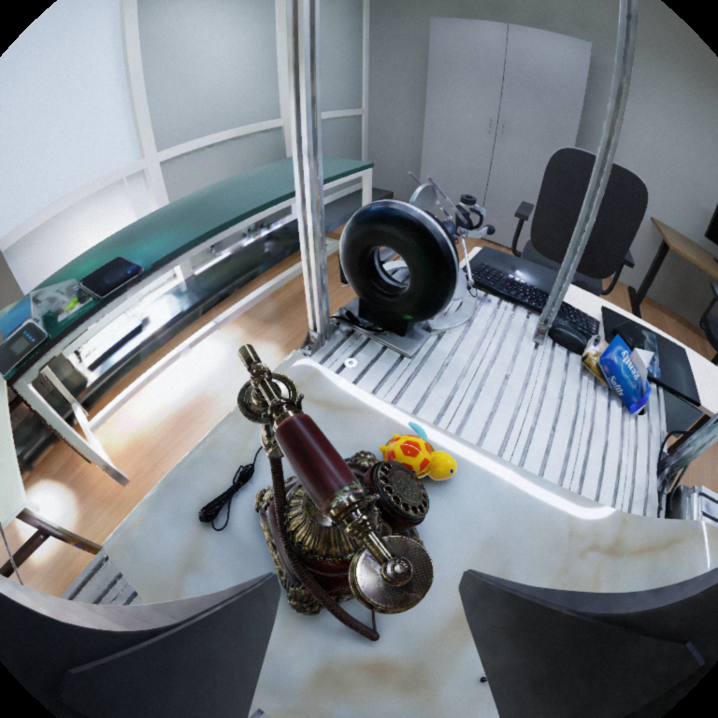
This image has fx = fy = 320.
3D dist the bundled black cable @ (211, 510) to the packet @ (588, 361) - 74.9cm.
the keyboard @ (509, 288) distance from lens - 75.9cm.
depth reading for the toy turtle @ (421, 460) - 41.9cm.
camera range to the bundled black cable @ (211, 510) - 38.9cm.
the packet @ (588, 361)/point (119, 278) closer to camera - The packet @ (588, 361).
